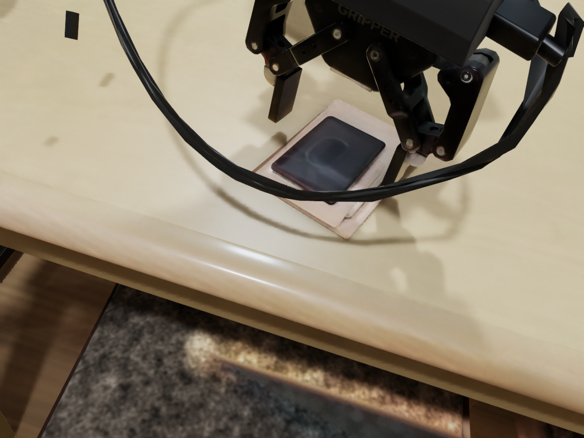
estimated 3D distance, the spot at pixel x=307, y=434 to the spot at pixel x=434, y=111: 0.355 meters
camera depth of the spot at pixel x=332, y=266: 0.315 meters
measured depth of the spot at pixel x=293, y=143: 0.374 meters
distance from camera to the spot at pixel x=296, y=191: 0.259 meters
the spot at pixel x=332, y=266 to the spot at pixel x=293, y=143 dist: 0.103 meters
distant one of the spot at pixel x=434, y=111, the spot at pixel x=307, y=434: The spot at pixel x=307, y=434
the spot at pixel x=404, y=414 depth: 0.592 meters
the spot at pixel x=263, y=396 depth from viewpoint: 0.575 meters
